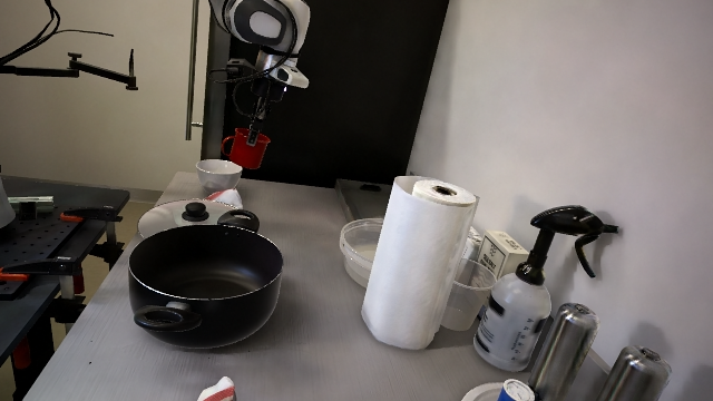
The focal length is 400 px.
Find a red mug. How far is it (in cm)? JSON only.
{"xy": [246, 154], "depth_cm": 101.6}
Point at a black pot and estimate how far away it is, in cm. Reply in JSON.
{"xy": [184, 279], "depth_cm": 77.7}
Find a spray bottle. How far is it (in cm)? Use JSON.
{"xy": [507, 311], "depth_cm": 67.9}
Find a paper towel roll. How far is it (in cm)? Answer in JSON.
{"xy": [436, 243], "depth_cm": 63.9}
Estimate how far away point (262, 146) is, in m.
1.03
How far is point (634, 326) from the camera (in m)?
0.58
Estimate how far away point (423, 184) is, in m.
0.69
